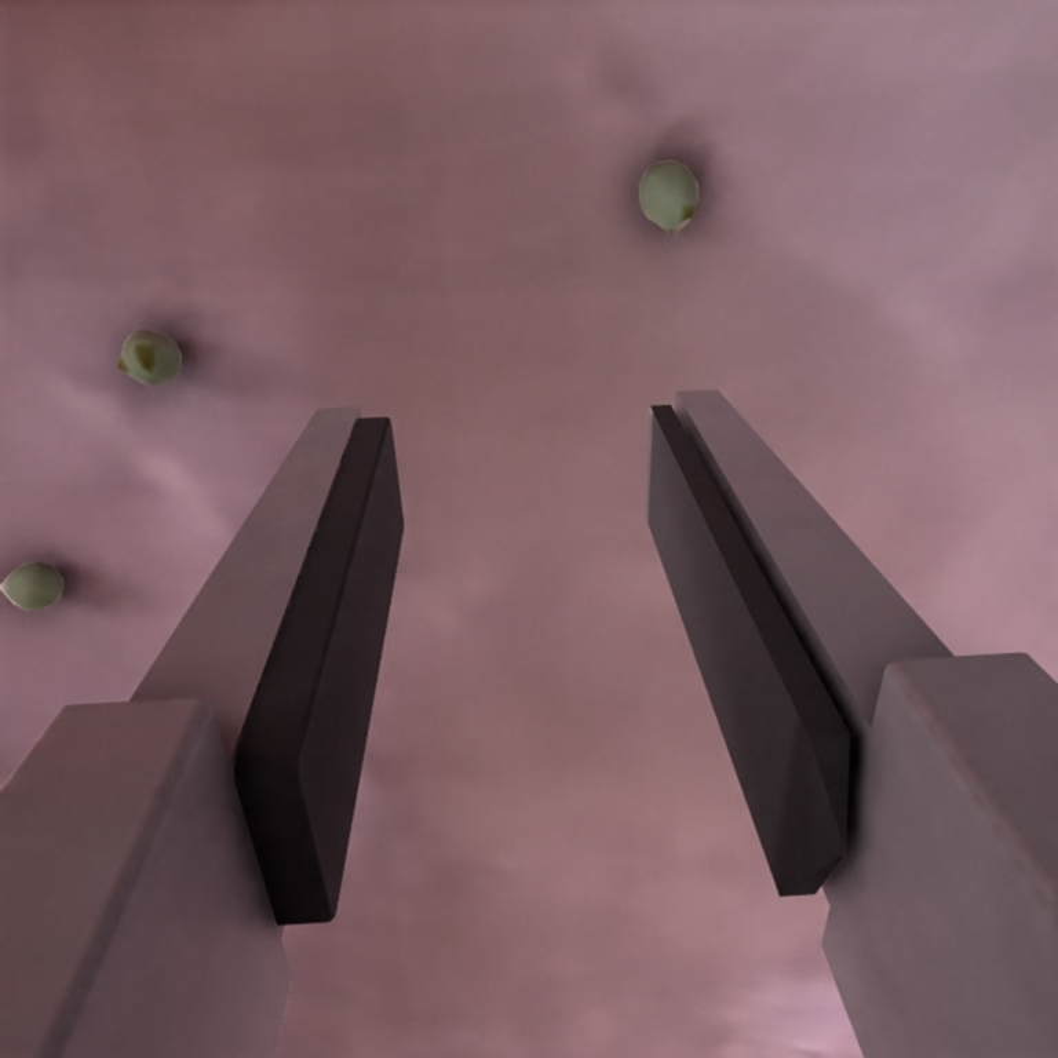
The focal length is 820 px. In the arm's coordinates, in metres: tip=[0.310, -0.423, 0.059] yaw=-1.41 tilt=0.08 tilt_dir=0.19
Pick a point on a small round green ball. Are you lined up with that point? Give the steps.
Small round green ball: at (657, 200)
Spot straight below the gripper: (503, 271)
Error right in the picture ≈ 0.036 m
Error up in the picture ≈ 0.016 m
Picture right, in the arm's axes = (cos(yaw), sin(yaw)) = (cos(-1.41), sin(-1.41)) = (0.160, -0.987)
Picture up, in the arm's axes = (-sin(yaw), cos(yaw)) = (0.987, 0.160)
Move = error right * picture right + error up * picture up = 0.036 * (0.160, -0.987) + 0.016 * (0.987, 0.160) = (0.022, -0.033) m
Goal = tip + move = (0.310, -0.423) + (0.022, -0.033) = (0.332, -0.456) m
Distance to move = sqrt(0.022^2 + (-0.033)^2) = 0.040 m
Lined up (within 0.02 m)? 0.040 >= 0.02, so no
